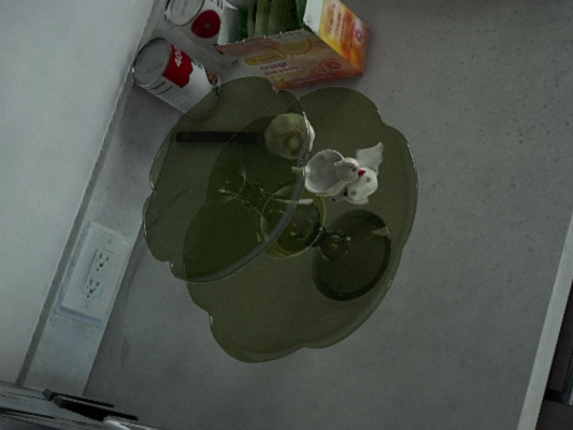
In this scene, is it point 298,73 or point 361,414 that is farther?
point 298,73

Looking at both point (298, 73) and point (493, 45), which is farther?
point (298, 73)

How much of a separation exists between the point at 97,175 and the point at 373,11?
437mm

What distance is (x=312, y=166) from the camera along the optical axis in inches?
37.07

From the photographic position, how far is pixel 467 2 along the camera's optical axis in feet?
3.52

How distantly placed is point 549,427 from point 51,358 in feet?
2.12

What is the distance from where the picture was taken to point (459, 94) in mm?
1033

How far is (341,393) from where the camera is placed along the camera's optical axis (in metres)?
0.99

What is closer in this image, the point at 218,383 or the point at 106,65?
the point at 218,383

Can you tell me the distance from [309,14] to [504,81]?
9.33 inches

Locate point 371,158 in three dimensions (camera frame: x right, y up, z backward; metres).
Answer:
(0.087, 0.058, -0.913)

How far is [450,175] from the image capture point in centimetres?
100.2

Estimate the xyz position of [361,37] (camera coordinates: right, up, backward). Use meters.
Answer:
(0.096, 0.226, -1.134)

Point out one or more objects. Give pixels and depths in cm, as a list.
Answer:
- green glass cake stand (210, 210): 88.5 cm
- china hen (332, 182): 93.9 cm

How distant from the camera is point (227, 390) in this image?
3.576ft

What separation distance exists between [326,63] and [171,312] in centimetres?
38.8

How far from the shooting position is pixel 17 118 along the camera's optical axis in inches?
45.10

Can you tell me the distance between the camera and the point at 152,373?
1177 mm
